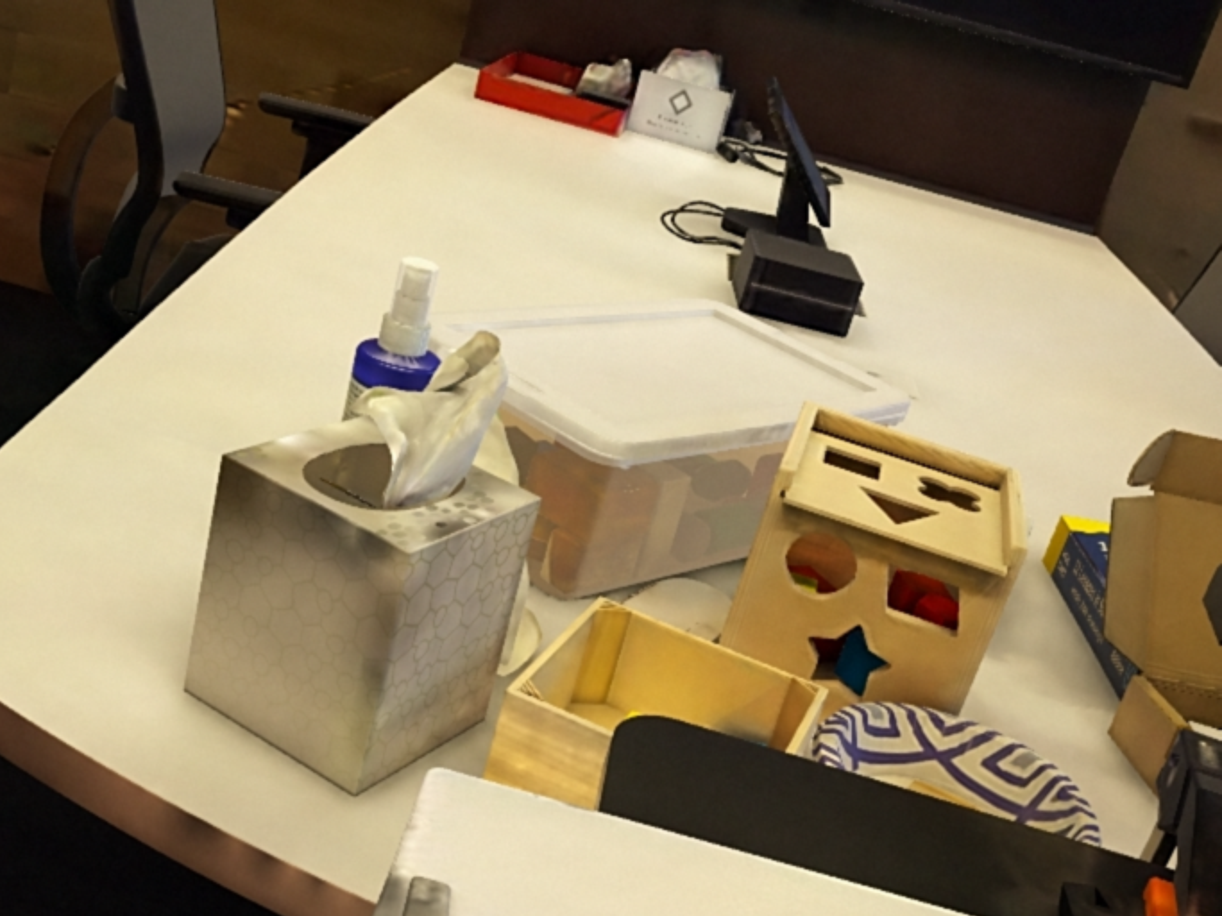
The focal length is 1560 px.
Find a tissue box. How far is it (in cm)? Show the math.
Location: (331, 625)
Edges: (204, 565), (504, 642)
Size in the image = √((504 - 204)² + (642 - 565)²) = 310 px
True size ≈ 15.4 cm
Depth = focal length · true size / size in the image = 1560 · 15.4 / 310 = 77.5 cm
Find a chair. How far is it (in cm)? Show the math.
Location: (172, 147)
Edges: (108, 341), (218, 34)
Size in the image = √((218 - 108)² + (341 - 34)²) = 326 px
True size ≈ 49.5 cm
Depth = focal length · true size / size in the image = 1560 · 49.5 / 326 = 236.9 cm
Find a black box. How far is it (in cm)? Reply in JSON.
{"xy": [788, 269], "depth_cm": 168.1}
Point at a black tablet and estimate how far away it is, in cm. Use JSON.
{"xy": [804, 185], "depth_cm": 195.0}
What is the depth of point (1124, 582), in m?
0.97
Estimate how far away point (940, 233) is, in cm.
243.3
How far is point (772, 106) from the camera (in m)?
1.96
